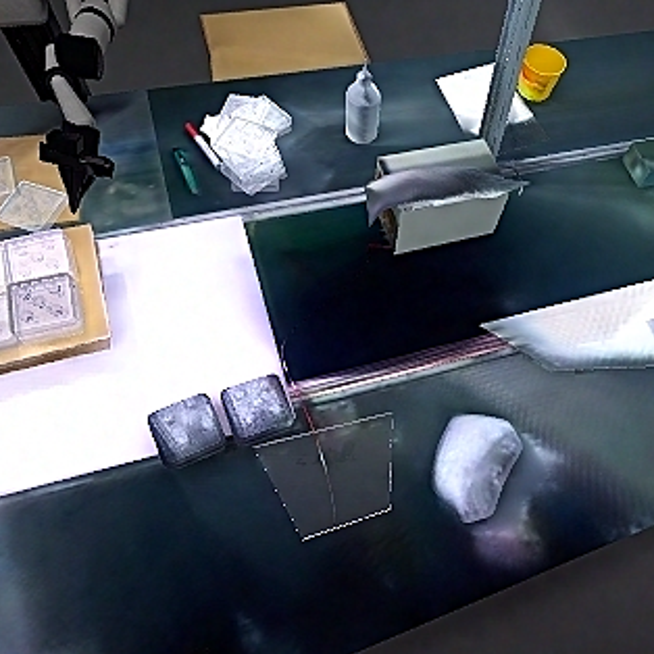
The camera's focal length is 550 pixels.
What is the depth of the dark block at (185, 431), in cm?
90.8
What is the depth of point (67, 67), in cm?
90.7
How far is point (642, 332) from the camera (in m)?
1.201
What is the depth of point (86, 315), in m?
0.993
